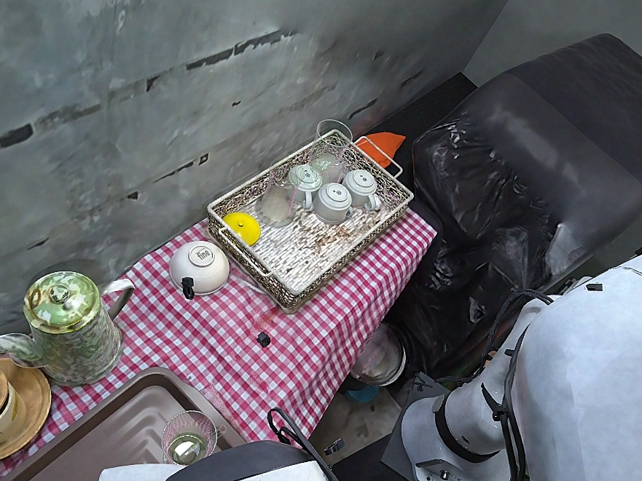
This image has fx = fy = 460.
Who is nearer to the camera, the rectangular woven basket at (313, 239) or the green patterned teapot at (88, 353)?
the green patterned teapot

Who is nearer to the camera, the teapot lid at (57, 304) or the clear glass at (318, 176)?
the teapot lid

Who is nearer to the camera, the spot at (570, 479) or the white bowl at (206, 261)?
the spot at (570, 479)

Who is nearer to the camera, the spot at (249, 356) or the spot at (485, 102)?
the spot at (249, 356)

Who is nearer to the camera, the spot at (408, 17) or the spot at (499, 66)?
the spot at (408, 17)

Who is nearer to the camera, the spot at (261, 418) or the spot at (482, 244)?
the spot at (261, 418)

